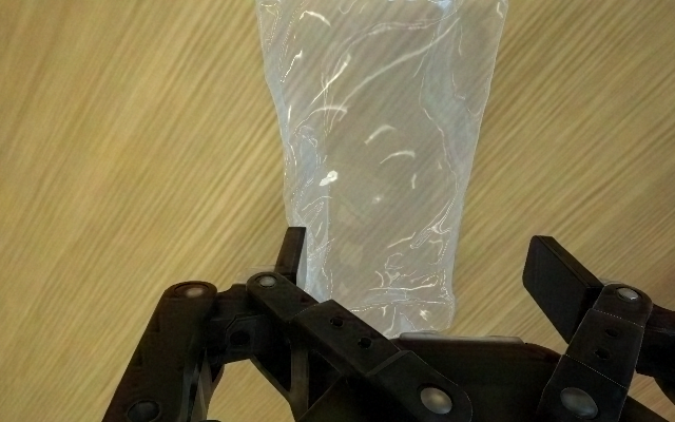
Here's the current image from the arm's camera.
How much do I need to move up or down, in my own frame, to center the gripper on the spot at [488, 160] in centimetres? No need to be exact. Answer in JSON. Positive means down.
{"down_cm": -2}

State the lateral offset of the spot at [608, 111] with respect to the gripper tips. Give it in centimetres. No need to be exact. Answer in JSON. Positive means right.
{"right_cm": 10}

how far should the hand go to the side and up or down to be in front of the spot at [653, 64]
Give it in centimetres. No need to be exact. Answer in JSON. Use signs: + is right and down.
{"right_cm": 12, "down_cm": -7}

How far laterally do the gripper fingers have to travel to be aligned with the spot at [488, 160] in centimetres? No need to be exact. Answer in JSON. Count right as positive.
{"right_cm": 5}

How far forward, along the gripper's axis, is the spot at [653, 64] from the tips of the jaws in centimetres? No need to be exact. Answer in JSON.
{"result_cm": 5}

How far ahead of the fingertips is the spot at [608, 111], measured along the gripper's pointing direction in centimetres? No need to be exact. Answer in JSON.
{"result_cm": 5}

